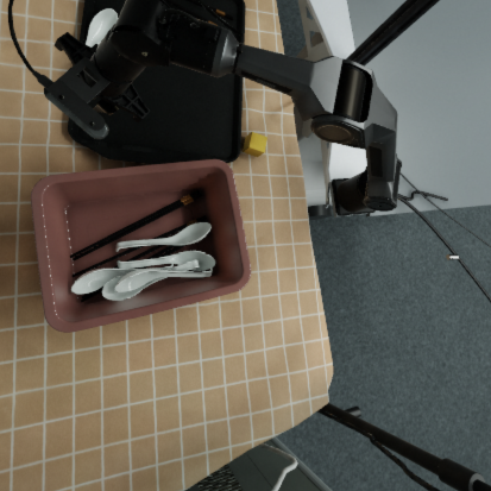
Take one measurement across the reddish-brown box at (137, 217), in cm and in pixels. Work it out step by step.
Real span ≈ 22.8 cm
Edges: (131, 166), (150, 313)
Span in the image = sqrt((150 - 131)^2 + (313 - 166)^2) = 148 px
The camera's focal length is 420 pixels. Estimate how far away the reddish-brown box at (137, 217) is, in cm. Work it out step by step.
Distance = focal length * real span / span in the image = 420 * 22.8 / 148 = 64.7 cm
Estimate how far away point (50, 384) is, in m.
0.633
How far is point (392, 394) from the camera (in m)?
1.701
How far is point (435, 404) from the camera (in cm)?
177.3
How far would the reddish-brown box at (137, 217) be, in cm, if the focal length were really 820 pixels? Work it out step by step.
Distance = focal length * real span / span in the image = 820 * 22.8 / 148 = 126.3 cm
